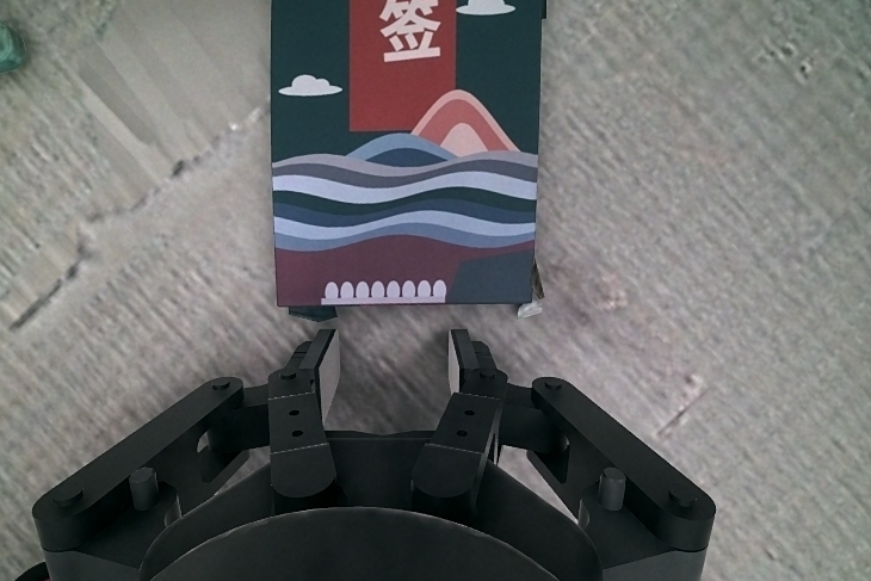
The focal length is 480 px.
(1) Is the surface at 611,297 at a distance of less than 4cm from the tips of the gripper fingers?
(A) Yes
(B) No
Solution: B
(2) What's the straight-line gap from fingertip to the green brush at 6,54?
(A) 29cm
(B) 19cm
(C) 46cm
(D) 12cm
Solution: B
(3) How far must the jaws travel forward to reach the level of the surface at 663,135?
(A) 6cm
(B) 20cm
(C) 11cm
(D) 3cm
Solution: D
(4) How far does the arm still need to advance before the fingertips are even with the surface at 671,6?
(A) 6cm
(B) 4cm
(C) 3cm
(D) 2cm
Solution: B
(5) What's the gripper-frame vertical offset between the gripper's line and the surface at 663,135?
(A) up 8cm
(B) down 8cm
Solution: A
(6) is the surface at 663,135 more right than the gripper fingers
(A) No
(B) Yes
Solution: B
(7) what sideways move puts the gripper in line with the surface at 671,6?
(A) right 11cm
(B) left 11cm
Solution: A
